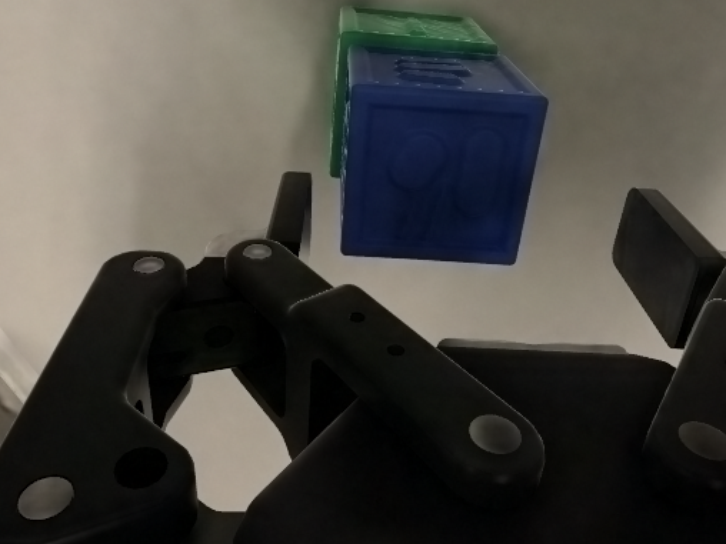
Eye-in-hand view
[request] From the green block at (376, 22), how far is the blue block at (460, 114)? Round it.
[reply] I'd say 9 centimetres.
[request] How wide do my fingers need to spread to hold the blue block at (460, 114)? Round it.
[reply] Maybe 5 centimetres.
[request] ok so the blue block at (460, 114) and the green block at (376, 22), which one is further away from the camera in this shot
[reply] The green block is further away.
